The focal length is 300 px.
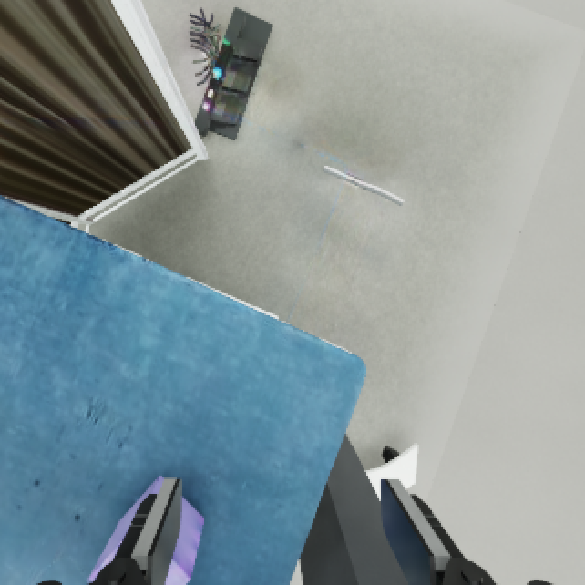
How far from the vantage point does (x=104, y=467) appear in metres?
0.381

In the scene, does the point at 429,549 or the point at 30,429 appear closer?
the point at 429,549

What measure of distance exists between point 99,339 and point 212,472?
211 mm

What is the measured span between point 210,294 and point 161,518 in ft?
0.904

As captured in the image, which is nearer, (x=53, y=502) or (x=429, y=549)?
(x=429, y=549)

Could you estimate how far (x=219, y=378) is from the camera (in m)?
0.388

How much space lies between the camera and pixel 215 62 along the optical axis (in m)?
0.953

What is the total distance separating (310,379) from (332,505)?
1.335ft

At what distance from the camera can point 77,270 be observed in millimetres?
349

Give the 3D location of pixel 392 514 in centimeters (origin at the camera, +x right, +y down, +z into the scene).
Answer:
(3.5, 8.2, 14.4)

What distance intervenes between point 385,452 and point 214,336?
1016mm

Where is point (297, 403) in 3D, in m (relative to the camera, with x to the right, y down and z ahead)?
(-0.005, 0.124, 0.403)

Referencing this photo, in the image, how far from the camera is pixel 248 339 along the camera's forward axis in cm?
38.7

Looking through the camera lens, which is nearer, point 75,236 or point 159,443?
point 75,236

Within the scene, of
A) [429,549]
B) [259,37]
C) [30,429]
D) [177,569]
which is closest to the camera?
[429,549]

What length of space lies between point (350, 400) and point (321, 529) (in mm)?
416

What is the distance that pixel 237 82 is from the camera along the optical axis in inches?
38.90

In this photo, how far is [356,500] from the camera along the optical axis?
744mm

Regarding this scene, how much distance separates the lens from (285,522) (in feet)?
1.367

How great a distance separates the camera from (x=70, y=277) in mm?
349

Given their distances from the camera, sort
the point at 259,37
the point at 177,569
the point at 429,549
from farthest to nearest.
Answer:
the point at 259,37 → the point at 177,569 → the point at 429,549

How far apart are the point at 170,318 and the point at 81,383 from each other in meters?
0.134

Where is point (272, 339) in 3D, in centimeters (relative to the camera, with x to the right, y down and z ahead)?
(-3.5, 5.0, 39.1)
